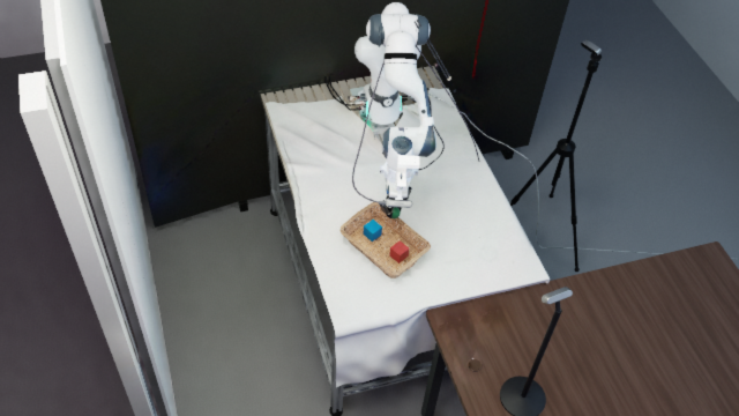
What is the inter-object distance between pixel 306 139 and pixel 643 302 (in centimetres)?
144.0

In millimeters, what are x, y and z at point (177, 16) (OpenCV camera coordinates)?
(-726, -721, 3085)

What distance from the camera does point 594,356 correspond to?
2.784 meters

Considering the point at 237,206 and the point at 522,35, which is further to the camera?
the point at 237,206

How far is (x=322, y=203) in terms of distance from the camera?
10.237 feet

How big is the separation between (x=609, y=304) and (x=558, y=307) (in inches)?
29.18

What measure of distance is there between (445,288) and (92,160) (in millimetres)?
1404

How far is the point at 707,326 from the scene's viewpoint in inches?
113.63

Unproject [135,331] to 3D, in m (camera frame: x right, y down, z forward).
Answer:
(-0.720, 0.379, 2.517)

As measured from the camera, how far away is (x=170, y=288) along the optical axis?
146.95 inches

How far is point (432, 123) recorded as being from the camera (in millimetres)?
2764

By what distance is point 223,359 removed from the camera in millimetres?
3510

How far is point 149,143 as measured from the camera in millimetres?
3483

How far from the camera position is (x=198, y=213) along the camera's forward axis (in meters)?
3.938

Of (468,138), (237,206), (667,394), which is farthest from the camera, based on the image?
(237,206)

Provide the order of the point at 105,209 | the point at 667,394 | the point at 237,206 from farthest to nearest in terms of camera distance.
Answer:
the point at 237,206, the point at 667,394, the point at 105,209

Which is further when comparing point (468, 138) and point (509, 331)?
point (468, 138)

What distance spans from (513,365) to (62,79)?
1714mm

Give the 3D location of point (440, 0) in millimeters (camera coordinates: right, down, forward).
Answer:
(299, -872, 3437)

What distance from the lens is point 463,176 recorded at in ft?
10.665

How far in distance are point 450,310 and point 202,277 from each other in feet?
4.564

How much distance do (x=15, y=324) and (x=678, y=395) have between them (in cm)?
271.4

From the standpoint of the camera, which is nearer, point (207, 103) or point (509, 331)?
point (509, 331)
